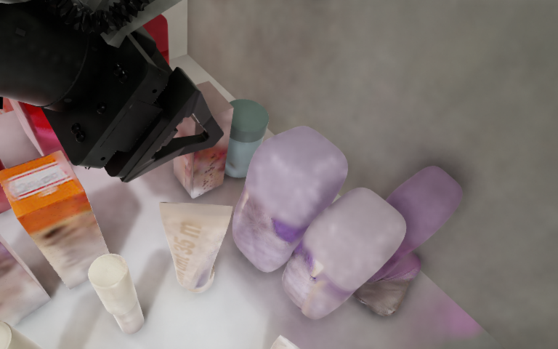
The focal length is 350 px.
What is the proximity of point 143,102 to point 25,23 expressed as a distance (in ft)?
0.172

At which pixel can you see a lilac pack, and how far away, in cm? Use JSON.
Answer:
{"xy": [277, 169], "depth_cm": 21.3}

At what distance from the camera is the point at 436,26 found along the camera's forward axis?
22.7 cm

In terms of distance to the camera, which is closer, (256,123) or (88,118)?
(88,118)

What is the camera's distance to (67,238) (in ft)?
0.721

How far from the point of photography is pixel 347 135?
32.7 cm

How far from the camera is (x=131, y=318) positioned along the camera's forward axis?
9.04 inches

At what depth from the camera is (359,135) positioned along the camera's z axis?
0.317 meters

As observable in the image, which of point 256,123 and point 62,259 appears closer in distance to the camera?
point 62,259

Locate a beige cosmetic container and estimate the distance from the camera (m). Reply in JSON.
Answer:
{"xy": [196, 233], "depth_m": 0.214}

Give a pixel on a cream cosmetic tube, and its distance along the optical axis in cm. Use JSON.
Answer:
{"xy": [131, 326], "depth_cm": 24.2}

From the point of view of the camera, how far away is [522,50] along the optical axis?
200 millimetres

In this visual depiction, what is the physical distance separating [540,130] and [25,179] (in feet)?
0.980

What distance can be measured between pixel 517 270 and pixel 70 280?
331 millimetres

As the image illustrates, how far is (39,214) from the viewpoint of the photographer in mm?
190

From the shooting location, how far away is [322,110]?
335 mm

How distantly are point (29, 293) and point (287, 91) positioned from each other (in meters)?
0.268

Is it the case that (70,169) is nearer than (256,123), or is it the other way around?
(70,169)

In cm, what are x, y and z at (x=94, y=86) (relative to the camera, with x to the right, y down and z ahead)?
(-9.0, -4.3, 17.3)

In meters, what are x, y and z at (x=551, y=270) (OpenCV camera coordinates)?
(0.191, 0.067, 0.248)
